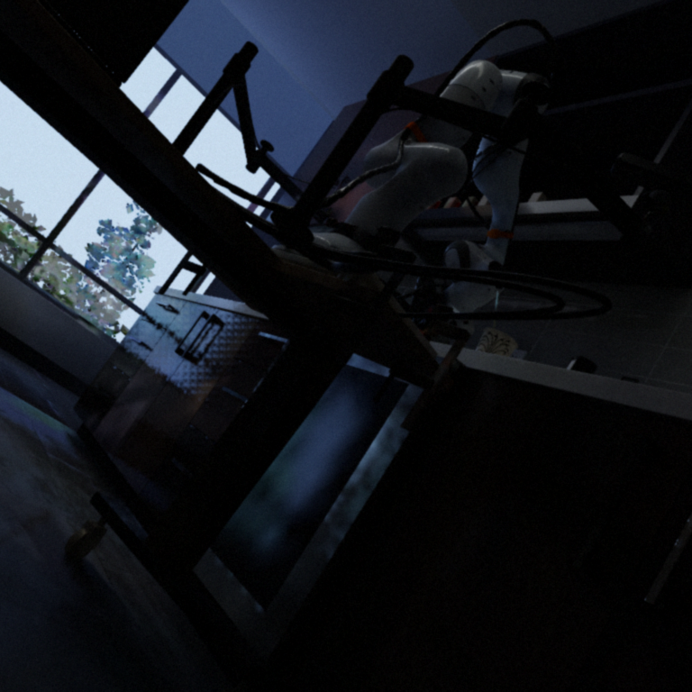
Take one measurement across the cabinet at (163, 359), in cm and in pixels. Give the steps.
Real size ≈ 72.6 cm
Endpoints: (102, 447), (202, 305)
Size in pixels = sqrt((202 - 102)^2 + (447 - 305)^2) = 174 px
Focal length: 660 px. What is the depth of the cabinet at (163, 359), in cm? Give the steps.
Depth = focal length * real size / size in pixels = 660 * 72.6 / 174 = 275.4 cm
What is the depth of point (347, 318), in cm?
116.3
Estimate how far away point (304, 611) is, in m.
1.290
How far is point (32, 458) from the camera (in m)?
2.195
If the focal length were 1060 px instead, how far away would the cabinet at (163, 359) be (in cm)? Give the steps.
Depth = focal length * real size / size in pixels = 1060 * 72.6 / 174 = 442.3 cm
